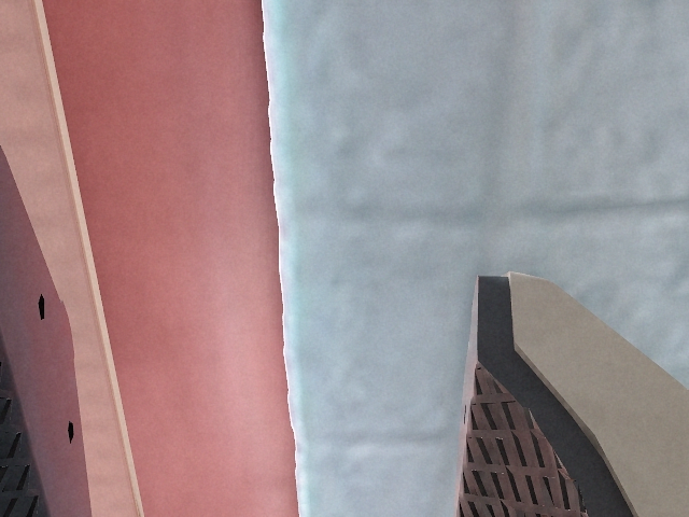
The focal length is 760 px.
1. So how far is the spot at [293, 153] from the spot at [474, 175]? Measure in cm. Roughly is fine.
Estimated: 2 cm.
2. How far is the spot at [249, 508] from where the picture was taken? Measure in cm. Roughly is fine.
The camera is 11 cm from the spot at [249, 508].
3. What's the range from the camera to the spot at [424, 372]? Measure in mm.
The depth is 92 mm.
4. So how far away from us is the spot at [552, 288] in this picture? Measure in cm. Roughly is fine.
Its depth is about 6 cm.
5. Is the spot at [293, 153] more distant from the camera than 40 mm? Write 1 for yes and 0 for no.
1
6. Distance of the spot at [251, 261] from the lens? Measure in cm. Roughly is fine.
Close to 9 cm.
